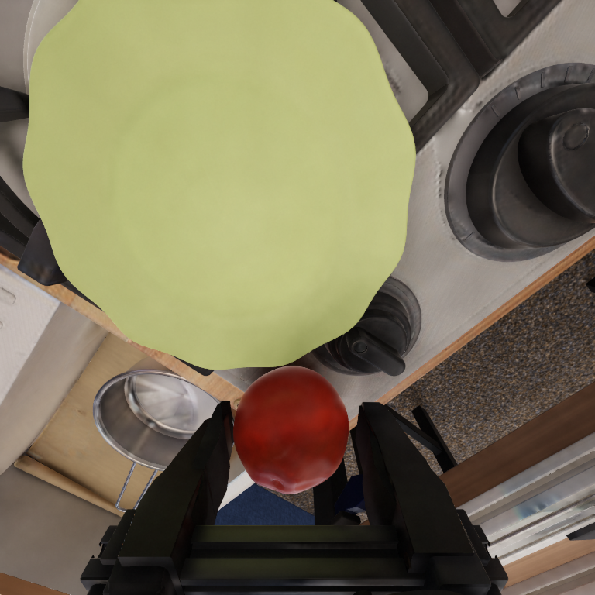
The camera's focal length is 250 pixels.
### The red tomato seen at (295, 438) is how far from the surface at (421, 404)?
approximately 91.7 centimeters

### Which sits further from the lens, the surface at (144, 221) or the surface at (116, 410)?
the surface at (116, 410)

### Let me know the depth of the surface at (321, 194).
approximately 6.6 centimeters

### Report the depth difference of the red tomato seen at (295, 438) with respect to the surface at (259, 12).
approximately 2.7 centimeters

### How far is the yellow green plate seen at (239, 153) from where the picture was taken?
approximately 6.2 centimeters

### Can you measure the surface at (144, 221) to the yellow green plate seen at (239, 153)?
approximately 3.2 centimeters

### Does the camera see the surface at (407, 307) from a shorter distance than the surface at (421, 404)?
yep

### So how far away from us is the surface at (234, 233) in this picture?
approximately 6.9 centimeters

